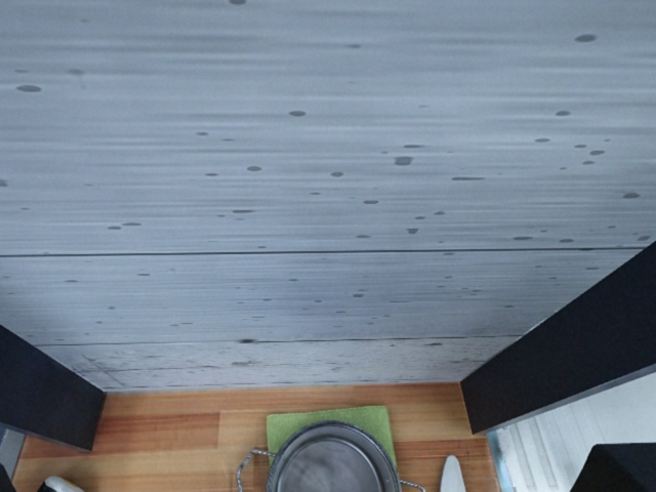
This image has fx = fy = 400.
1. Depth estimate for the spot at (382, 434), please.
34.2 cm
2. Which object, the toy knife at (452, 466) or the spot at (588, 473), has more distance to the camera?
The toy knife at (452, 466)
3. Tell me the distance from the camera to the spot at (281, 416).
34.2 cm
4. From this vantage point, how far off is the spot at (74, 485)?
29.5 cm
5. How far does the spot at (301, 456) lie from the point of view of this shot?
32.5 cm
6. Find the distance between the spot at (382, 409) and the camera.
35.4 cm
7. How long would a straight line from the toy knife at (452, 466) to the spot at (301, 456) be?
12.4 cm
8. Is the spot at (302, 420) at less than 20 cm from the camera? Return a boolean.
False
